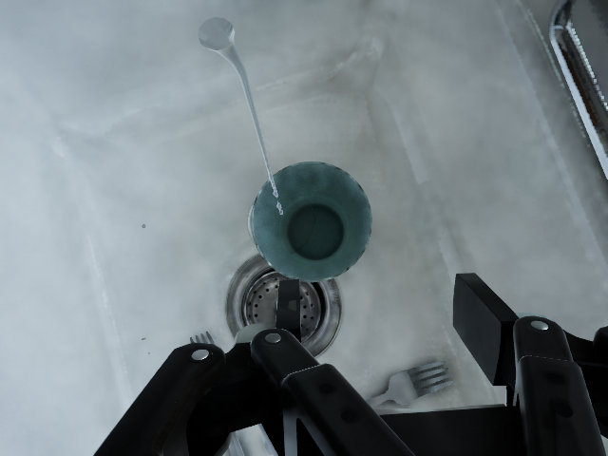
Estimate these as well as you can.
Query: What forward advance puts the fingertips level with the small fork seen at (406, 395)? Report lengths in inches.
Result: 8.1
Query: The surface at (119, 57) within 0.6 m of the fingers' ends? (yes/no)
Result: yes
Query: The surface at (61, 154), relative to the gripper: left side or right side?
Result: left
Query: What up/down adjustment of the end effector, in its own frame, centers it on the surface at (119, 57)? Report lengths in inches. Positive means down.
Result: -4.0
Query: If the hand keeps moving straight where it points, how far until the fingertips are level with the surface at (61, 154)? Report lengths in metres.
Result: 0.308
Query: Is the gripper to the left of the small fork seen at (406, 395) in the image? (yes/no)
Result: yes
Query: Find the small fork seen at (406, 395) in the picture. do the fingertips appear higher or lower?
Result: higher
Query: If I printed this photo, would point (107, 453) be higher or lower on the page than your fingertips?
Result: lower
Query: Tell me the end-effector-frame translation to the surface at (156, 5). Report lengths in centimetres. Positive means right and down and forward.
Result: [-13.2, -13.7, 23.9]
